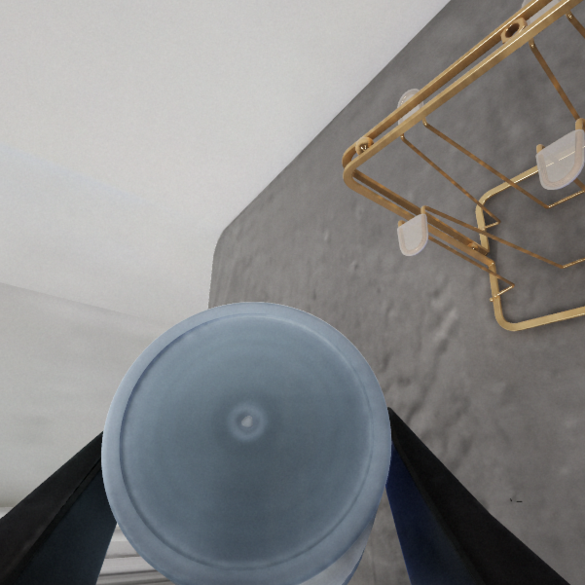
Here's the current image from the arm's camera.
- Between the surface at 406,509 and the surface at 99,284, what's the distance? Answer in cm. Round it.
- Approx. 118 centimetres.
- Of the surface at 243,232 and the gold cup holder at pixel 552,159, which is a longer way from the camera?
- The surface at 243,232.
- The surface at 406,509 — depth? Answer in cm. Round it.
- Approx. 9 centimetres.
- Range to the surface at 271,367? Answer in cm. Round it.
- Approx. 9 centimetres.
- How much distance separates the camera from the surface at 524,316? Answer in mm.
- Approx. 323 millimetres.
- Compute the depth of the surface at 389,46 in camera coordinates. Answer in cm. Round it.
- Approx. 54 centimetres.
